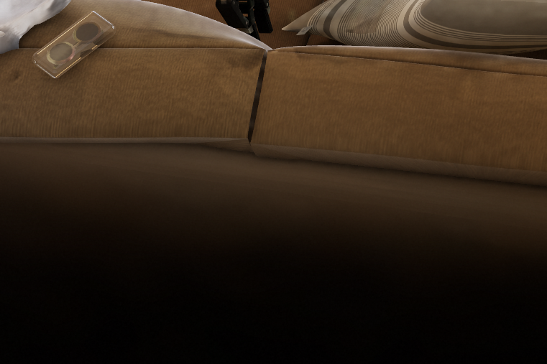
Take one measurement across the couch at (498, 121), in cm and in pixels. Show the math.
Real size ≈ 16.6 cm
Endpoints: (492, 180), (506, 55)
Apparent size = √((506 − 492)² + (180 − 55)²) = 126 px
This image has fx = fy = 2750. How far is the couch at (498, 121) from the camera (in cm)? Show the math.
Distance from the camera = focal length × real size ÷ apparent size = 2750 × 16.6 ÷ 126 = 362.3 cm
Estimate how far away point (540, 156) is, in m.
3.55
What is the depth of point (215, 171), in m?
3.67
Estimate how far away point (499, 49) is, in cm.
376.0
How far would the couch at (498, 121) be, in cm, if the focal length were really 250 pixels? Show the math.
Distance from the camera = focal length × real size ÷ apparent size = 250 × 16.6 ÷ 126 = 32.9 cm
